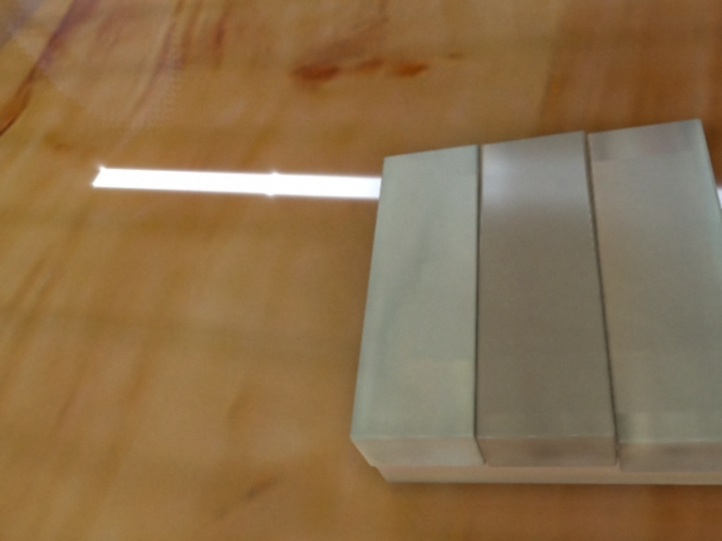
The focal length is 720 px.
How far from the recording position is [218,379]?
0.193 meters

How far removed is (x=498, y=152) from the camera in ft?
0.558

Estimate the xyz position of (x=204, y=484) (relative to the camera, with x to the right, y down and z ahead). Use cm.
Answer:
(-3.8, 5.2, 17.6)

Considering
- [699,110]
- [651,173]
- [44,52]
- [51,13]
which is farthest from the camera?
[51,13]

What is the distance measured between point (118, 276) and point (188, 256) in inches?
0.95

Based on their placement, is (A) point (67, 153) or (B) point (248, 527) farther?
(A) point (67, 153)

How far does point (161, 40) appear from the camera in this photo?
1.006 feet

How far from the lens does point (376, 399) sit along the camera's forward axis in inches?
5.56

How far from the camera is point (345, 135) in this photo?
0.236 metres

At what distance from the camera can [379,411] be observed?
5.49 inches

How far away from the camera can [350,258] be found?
0.669 feet

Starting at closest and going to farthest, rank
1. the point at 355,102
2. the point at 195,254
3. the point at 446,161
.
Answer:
1. the point at 446,161
2. the point at 195,254
3. the point at 355,102

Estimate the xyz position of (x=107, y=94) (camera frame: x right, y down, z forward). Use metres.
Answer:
(-0.103, -0.072, 0.294)

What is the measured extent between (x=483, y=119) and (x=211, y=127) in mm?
99

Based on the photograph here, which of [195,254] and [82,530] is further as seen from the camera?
[195,254]

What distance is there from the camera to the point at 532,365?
0.445 ft

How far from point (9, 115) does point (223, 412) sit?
0.195 m

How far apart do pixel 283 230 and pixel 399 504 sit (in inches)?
3.66

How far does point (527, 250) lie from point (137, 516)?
11.2 centimetres

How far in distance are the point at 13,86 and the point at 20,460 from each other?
0.632 feet

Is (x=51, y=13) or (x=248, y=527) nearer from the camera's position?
(x=248, y=527)

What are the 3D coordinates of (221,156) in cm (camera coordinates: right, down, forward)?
(-4.8, -3.9, 24.8)

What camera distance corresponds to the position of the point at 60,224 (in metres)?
0.252
